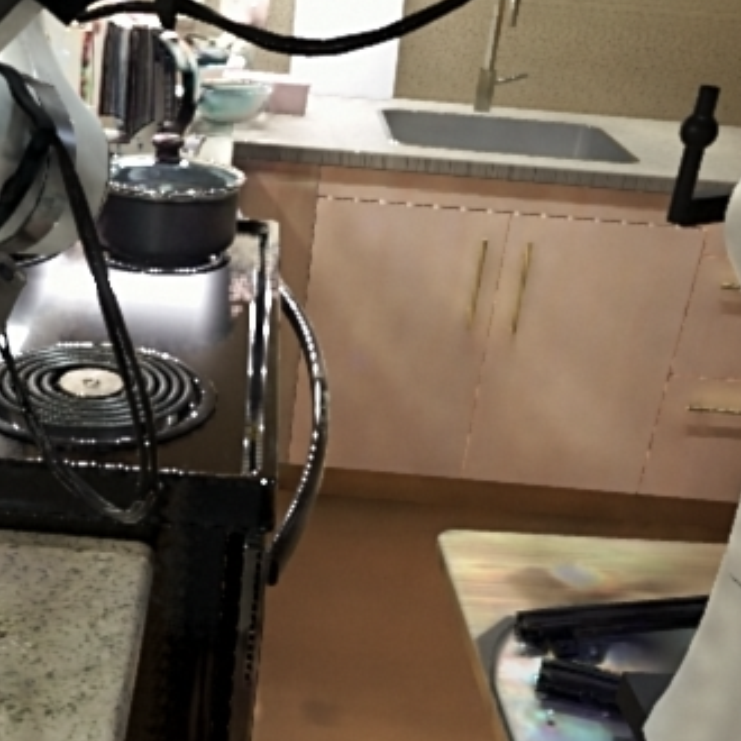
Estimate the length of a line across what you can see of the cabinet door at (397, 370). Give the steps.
Physical size: about 63.0 cm
Opposite edges: (388, 471), (412, 204)
Apparent size = sqrt((412 - 388)^2 + (471 - 204)^2) = 268 px
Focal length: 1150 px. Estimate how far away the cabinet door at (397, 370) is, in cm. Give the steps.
Distance from the camera = focal length * physical size / apparent size = 1150 * 63.0 / 268 = 270.3 cm
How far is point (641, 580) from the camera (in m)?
1.026
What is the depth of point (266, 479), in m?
0.928
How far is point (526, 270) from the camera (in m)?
2.419
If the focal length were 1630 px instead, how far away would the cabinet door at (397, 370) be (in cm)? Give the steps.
Distance from the camera = focal length * physical size / apparent size = 1630 * 63.0 / 268 = 383.2 cm
